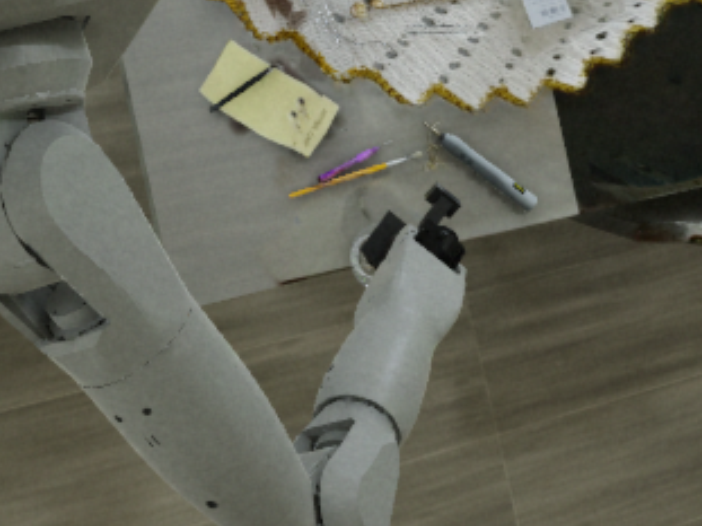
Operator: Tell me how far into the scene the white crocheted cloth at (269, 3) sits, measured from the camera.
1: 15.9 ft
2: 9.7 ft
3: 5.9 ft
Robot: 3: 5.9 ft
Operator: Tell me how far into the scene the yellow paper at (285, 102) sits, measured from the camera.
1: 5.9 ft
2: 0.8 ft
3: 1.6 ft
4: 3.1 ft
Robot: 1: 5.9 ft
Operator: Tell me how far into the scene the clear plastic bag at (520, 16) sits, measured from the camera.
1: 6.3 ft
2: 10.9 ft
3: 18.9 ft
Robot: 1: 6.3 ft
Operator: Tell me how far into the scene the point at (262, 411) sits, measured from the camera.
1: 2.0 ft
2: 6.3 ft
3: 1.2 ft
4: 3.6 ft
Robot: 4: 3.6 ft
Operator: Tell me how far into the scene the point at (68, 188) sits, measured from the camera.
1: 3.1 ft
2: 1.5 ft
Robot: 1: 3.1 ft
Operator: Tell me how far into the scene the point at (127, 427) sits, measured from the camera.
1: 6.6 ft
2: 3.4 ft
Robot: 2: 3.4 ft
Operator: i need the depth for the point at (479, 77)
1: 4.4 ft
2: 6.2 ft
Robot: 2: 6.2 ft
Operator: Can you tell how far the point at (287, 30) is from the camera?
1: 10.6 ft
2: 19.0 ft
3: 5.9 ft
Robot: 3: 5.9 ft
